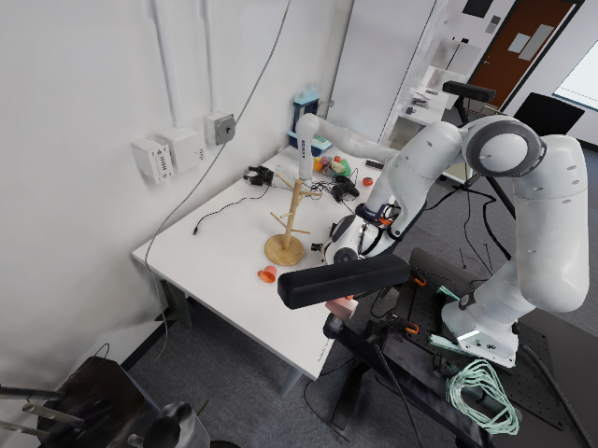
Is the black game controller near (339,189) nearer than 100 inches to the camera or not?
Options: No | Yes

Yes

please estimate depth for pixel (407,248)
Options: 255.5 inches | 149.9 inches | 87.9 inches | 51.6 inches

87.9 inches

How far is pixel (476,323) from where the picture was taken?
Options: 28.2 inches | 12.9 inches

28.2 inches

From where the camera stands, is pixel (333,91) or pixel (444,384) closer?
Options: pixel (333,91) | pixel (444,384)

pixel (444,384)

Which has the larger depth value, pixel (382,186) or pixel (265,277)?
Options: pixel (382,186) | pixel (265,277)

pixel (382,186)

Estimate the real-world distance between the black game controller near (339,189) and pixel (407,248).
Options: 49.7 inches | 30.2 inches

49.7 inches

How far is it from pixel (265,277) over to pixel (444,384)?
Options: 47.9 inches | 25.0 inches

25.0 inches

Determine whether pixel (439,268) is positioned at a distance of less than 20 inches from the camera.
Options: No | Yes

No

